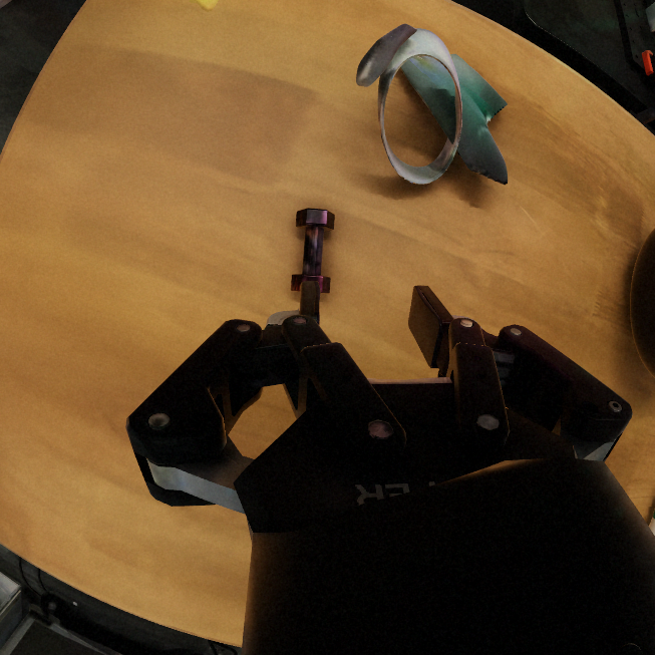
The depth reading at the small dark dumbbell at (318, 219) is 20.3 centimeters.
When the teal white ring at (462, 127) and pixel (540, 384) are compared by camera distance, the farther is the teal white ring at (462, 127).
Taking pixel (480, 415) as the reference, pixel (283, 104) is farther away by 13.3 centimeters.
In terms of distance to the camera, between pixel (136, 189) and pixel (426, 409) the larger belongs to pixel (136, 189).
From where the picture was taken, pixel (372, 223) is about 22.7 centimeters away.
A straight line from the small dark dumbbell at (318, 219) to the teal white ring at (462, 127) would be 11.1 centimeters long.
